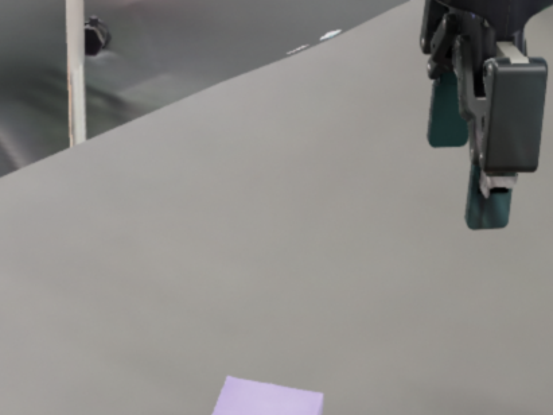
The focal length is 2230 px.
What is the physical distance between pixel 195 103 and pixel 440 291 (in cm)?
32.6

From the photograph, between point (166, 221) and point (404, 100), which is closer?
point (166, 221)

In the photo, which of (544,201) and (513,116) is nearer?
(513,116)

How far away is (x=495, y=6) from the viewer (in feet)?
3.63

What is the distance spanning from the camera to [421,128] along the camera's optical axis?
179.1 cm

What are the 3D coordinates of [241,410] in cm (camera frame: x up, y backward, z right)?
(-11.8, -130.1, -2.0)

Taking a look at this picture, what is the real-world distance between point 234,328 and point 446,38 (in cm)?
39.1

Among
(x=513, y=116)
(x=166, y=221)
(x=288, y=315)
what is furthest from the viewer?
(x=166, y=221)

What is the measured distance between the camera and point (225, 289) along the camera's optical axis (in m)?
1.54

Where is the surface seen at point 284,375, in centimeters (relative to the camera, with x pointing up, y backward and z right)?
(-10.9, -145.3, 0.5)

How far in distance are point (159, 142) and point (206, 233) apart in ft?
0.48

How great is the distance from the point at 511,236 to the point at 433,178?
98 millimetres

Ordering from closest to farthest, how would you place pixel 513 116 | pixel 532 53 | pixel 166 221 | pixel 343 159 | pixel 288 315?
pixel 513 116, pixel 288 315, pixel 166 221, pixel 343 159, pixel 532 53

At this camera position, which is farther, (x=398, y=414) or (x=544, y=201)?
(x=544, y=201)

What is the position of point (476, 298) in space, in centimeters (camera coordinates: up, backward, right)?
(-6.4, -156.2, 14.0)

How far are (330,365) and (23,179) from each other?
1.045 ft

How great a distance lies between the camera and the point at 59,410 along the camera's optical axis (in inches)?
54.92

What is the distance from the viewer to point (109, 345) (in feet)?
4.81

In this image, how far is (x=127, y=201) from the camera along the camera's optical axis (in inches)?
64.64

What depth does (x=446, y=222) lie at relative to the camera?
165.5 cm

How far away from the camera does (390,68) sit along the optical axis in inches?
74.31

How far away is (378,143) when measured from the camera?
1761mm

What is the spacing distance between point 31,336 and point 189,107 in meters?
0.37
